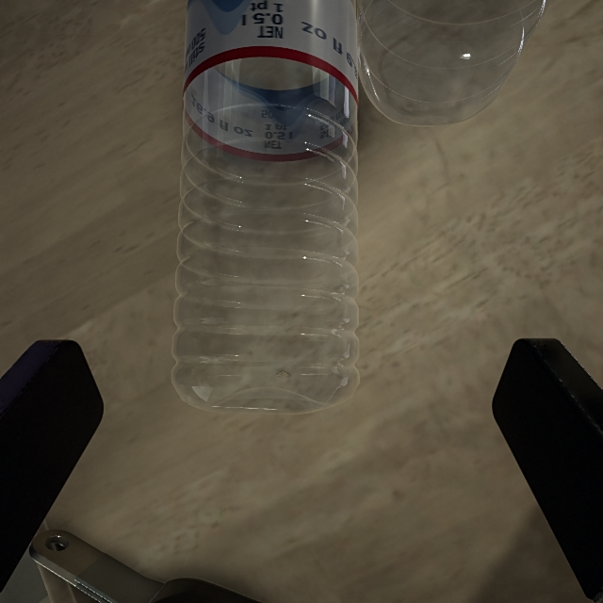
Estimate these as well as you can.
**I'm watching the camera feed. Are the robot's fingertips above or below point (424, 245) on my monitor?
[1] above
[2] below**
2

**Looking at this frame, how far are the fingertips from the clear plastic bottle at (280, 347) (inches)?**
0.5 in

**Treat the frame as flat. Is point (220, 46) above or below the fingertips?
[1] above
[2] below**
1

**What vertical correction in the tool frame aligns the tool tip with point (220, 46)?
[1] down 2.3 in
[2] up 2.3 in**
2

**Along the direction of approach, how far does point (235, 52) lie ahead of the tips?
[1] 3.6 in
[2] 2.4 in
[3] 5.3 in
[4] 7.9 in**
2

